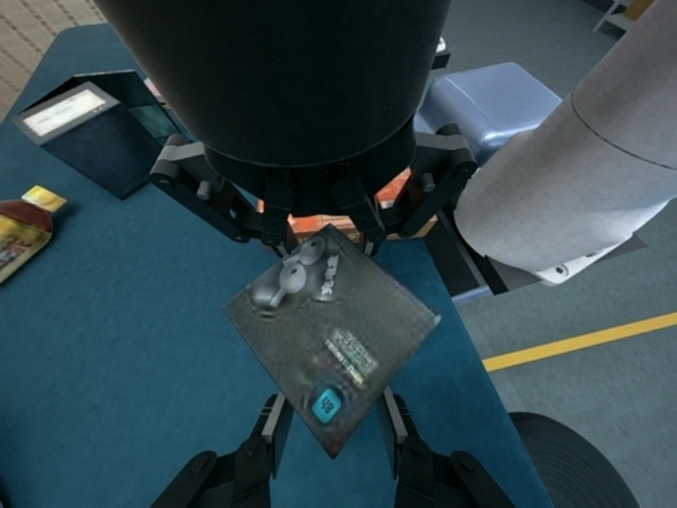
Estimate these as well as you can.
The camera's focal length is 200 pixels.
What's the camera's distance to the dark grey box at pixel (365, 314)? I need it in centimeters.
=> 13 centimeters
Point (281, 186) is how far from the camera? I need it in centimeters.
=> 8 centimeters
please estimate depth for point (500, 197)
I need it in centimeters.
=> 21 centimeters
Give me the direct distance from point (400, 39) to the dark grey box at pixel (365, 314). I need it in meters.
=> 0.12 meters
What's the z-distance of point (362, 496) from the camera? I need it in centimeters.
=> 18 centimeters
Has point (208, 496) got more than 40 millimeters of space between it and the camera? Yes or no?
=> yes
